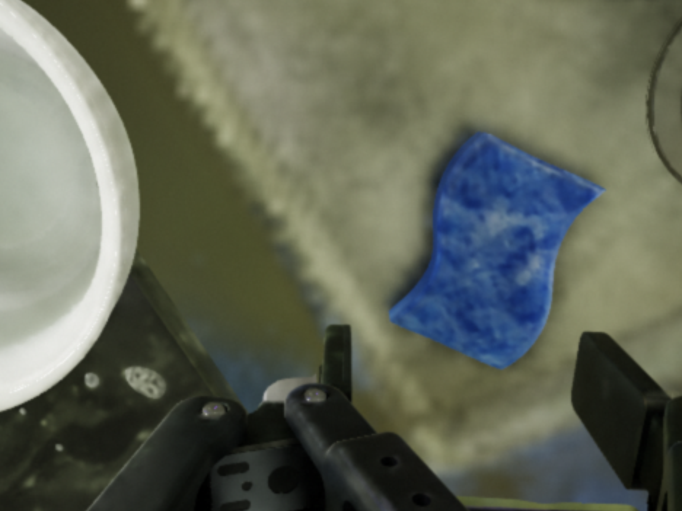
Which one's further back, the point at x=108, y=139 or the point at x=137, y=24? The point at x=137, y=24
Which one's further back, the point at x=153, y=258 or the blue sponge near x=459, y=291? The blue sponge near x=459, y=291
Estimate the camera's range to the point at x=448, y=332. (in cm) 32.9 centimeters
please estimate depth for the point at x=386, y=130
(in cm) 32.1 centimeters
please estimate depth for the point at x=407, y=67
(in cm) 31.2 centimeters
